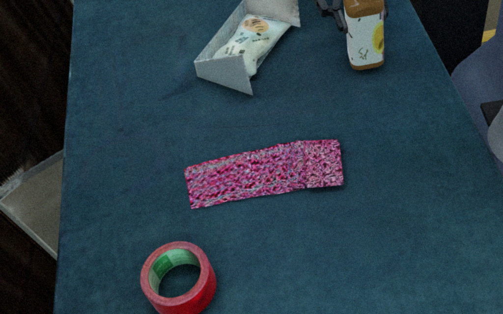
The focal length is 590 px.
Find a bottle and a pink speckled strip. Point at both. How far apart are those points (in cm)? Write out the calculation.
Bottle: pixel (357, 20), depth ≈ 96.8 cm
Pink speckled strip: pixel (242, 174), depth ≈ 96.7 cm
Gap across the image ≈ 31.6 cm
Depth gap = 96.8 - 96.7 = 0.1 cm
Straight-line distance = √(gap across the image² + depth gap²) = √(31.6² + 0.1²) = 31.6 cm
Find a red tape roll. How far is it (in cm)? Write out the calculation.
Position in the image: (164, 255)
Edges: (140, 277), (216, 277)
Span in pixels = 216 - 140 = 76 px
True span ≈ 10.7 cm
Distance from the camera = focal length × true span / span in pixels = 590 × 10.7 / 76 = 83.1 cm
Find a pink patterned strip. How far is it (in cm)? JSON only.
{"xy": [269, 172], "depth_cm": 95.9}
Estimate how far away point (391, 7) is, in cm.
115.7
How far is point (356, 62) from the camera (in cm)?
104.3
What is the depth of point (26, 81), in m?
1.612
